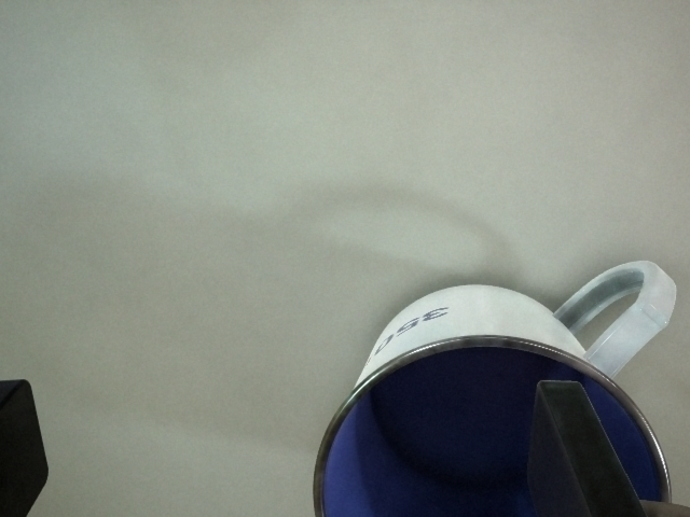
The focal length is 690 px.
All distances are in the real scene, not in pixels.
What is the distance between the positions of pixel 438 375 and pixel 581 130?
0.108 m

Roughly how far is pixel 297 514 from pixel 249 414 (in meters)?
0.049

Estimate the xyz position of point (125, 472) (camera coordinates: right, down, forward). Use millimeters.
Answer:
(-97, 94, 307)

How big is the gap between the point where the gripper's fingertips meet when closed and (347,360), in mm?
150

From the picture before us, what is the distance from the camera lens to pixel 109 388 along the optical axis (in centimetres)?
30.0

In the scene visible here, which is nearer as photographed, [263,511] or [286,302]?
[286,302]

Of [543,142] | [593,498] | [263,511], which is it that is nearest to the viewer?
[593,498]

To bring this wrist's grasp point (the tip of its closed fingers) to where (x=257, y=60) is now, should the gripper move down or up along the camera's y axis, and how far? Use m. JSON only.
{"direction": "up", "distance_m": 0.099}

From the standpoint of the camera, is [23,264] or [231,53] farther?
[23,264]

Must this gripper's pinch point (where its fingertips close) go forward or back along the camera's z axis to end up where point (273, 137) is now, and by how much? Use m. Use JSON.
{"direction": "forward", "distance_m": 0.135}

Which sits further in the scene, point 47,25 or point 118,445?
point 118,445

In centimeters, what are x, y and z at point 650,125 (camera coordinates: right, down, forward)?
(11.0, -4.8, 24.7)

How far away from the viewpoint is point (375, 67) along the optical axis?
25.7 centimetres

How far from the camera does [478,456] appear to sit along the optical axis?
0.278 m

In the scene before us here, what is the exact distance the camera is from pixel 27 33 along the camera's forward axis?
0.274 meters

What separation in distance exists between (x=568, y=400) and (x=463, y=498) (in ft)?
0.585

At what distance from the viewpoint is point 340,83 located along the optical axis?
0.260 m

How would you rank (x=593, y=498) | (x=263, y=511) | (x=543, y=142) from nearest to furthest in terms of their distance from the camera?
(x=593, y=498) < (x=543, y=142) < (x=263, y=511)

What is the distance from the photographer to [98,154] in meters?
0.279

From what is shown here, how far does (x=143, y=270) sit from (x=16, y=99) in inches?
3.33

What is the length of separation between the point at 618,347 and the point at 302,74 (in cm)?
14.9

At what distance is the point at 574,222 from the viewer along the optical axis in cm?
25.7

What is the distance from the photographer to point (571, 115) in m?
0.250

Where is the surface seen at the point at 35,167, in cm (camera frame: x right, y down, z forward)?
(-12.6, -3.7, 28.4)

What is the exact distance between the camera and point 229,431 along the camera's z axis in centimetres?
29.6

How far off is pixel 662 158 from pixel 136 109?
7.88 inches

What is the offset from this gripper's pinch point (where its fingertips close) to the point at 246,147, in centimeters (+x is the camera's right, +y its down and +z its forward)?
(-2.8, -6.8, 13.7)
